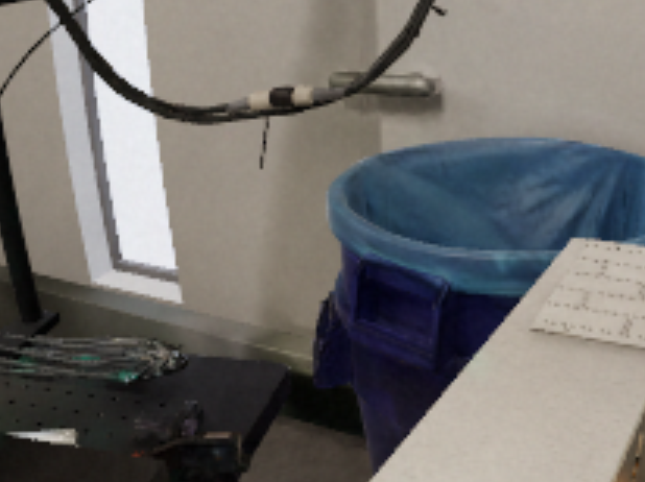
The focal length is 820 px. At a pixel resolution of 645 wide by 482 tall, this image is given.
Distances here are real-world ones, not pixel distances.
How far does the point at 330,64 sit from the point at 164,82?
49.5 cm

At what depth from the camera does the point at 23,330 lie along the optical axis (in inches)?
33.58

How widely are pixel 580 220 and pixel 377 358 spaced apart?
0.51 metres

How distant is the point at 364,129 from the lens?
1711mm

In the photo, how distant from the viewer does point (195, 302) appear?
2199 mm

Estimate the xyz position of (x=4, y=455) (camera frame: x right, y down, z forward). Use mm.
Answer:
(-242, 151, 566)

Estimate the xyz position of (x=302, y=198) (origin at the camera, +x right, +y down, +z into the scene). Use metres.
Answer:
(-0.047, -0.096, 1.869)

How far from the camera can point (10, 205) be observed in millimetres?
821

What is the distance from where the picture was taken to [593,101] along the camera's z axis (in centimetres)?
141.6

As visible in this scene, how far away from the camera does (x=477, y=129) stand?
5.141 feet

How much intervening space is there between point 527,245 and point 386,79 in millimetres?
428

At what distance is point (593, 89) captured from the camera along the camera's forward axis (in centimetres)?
140.7

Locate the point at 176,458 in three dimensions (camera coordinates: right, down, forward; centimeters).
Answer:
(-11.1, 15.6, 58.2)

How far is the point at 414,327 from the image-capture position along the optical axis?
3.405 feet

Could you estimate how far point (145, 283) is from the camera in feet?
7.82
